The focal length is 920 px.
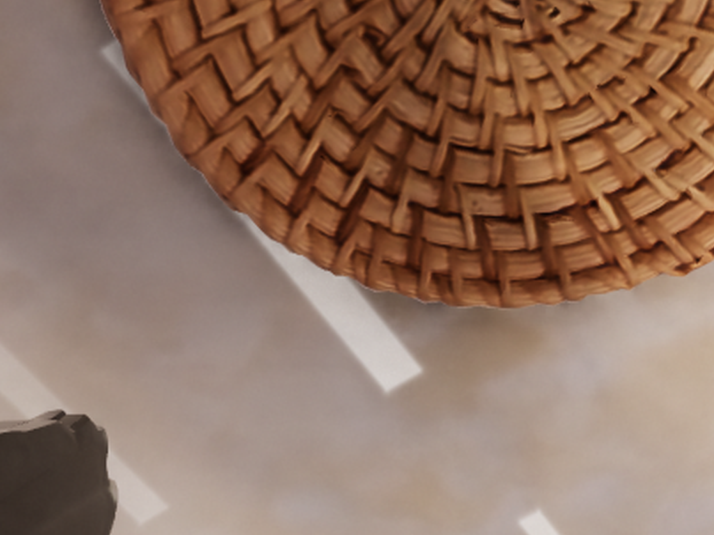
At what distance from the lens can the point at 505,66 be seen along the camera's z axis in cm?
12.0

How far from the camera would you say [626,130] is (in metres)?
0.12

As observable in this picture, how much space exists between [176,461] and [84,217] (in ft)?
0.15

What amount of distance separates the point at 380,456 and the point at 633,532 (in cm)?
4.8

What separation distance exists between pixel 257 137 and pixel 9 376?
0.06 meters

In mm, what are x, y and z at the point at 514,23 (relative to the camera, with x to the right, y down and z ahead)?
(21, -32, 118)

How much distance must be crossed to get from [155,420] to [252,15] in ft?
0.24

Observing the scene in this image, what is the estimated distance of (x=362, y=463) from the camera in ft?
0.52

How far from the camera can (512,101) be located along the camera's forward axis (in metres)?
0.12

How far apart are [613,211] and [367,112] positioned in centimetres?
3.8

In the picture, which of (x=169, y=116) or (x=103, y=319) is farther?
(x=103, y=319)

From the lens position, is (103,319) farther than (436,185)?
Yes

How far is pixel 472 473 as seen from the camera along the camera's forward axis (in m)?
0.16

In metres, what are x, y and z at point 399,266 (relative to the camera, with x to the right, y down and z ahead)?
(0.006, 0.000, 0.135)

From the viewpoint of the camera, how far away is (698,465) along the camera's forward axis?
0.16m

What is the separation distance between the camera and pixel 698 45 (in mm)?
118

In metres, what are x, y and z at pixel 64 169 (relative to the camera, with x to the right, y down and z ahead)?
(-0.043, -0.014, 0.138)

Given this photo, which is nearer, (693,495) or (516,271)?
(516,271)

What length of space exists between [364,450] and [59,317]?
0.178 feet

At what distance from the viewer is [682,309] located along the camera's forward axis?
143 mm

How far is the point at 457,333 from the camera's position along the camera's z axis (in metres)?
0.15
